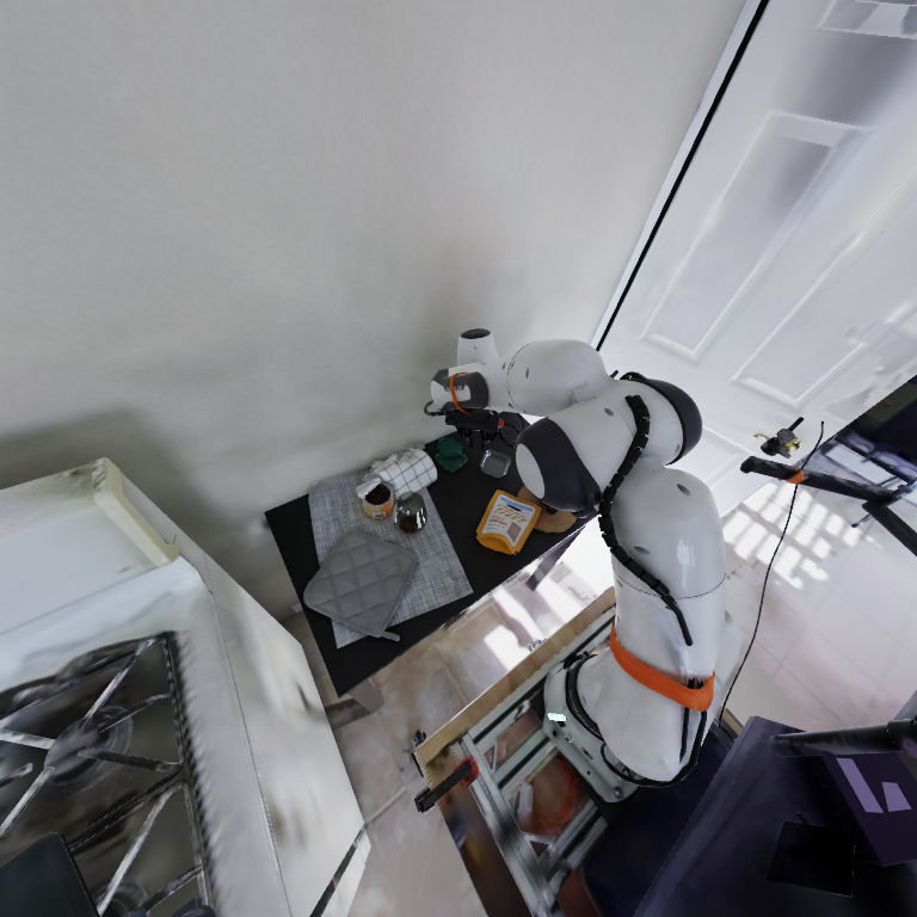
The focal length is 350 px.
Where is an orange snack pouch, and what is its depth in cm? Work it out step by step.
Location: (502, 531)
Edge pixels: (484, 513), (528, 533)
Size in pixels = sqrt((528 - 484)**2 + (533 - 513)**2) = 48 px
Real size ~ 13.4 cm
Distance from the camera = focal length * real size / size in pixels = 350 * 13.4 / 48 = 97.7 cm
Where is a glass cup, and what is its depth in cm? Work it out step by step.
Location: (407, 522)
Edge pixels: (410, 491), (410, 536)
Size in pixels = 536 - 491 = 45 px
Real size ~ 11.5 cm
Distance from the camera = focal length * real size / size in pixels = 350 * 11.5 / 45 = 89.4 cm
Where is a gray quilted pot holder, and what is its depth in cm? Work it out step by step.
Location: (351, 574)
Edge pixels: (347, 625), (381, 539)
Size in pixels = sqrt((381 - 347)**2 + (625 - 539)**2) = 92 px
Real size ~ 21.3 cm
Distance from the camera = focal length * real size / size in pixels = 350 * 21.3 / 92 = 81.0 cm
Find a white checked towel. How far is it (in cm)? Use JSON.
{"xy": [397, 467], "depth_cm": 97.8}
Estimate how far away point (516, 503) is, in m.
1.030
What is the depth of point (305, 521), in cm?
93.2
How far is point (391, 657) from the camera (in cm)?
75.1
